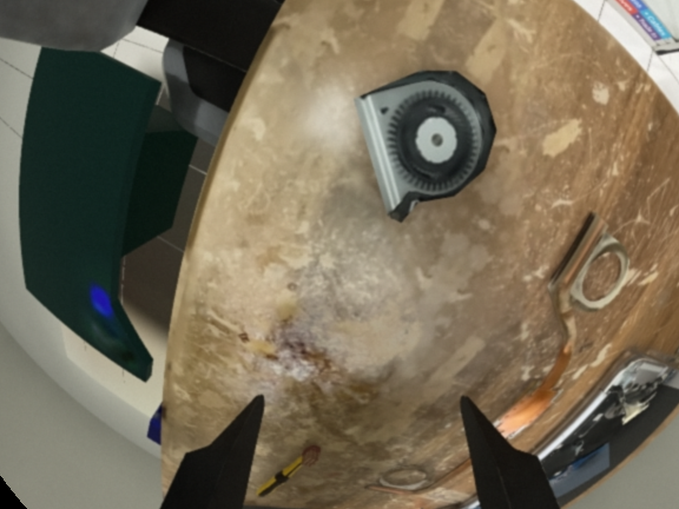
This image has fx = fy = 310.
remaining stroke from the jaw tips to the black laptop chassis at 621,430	4.5cm
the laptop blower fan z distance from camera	11.8cm
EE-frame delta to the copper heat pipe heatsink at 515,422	Right 10.8cm, down 10.6cm, forward 5.3cm
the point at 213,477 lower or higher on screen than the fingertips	Lower
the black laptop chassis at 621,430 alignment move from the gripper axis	Right 25.6cm, down 17.4cm
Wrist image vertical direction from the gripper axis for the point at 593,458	Down
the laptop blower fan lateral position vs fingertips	Right 2.5cm
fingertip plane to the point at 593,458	4.3cm
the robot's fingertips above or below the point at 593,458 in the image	Above
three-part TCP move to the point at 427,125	Right 2.5cm, up 8.7cm, forward 5.0cm
